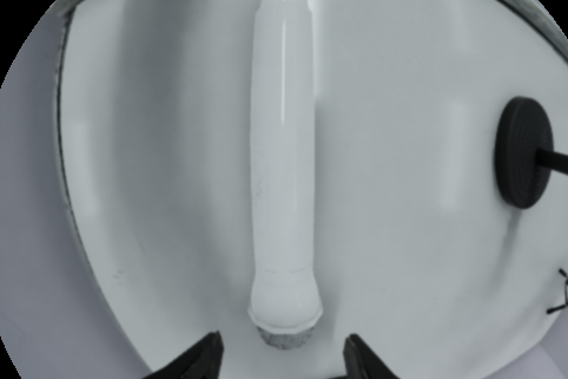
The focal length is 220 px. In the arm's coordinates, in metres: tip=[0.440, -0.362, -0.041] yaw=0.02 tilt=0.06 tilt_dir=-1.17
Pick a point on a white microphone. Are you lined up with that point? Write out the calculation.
White microphone: at (272, 157)
Spot straight below the gripper: (283, 296)
Offset right in the picture ≈ -0.003 m
Offset up in the picture ≈ 0.074 m
Picture right, in the arm's axes = (cos(yaw), sin(yaw)) = (cos(0.02), sin(0.02)) = (1.000, 0.020)
Picture up, in the arm's axes = (-sin(yaw), cos(yaw)) = (-0.020, 1.000)
Move = offset right · picture right + offset up · picture up = -0.003 · (1.000, 0.020) + 0.074 · (-0.020, 1.000) = (-0.004, 0.074) m
Goal = tip + move = (0.440, -0.362) + (-0.004, 0.074) = (0.436, -0.288) m
Length of the move = √((-0.004)² + 0.074²) = 0.074 m
Lined up (within 0.02 m)? 0.074 ≥ 0.02, so no
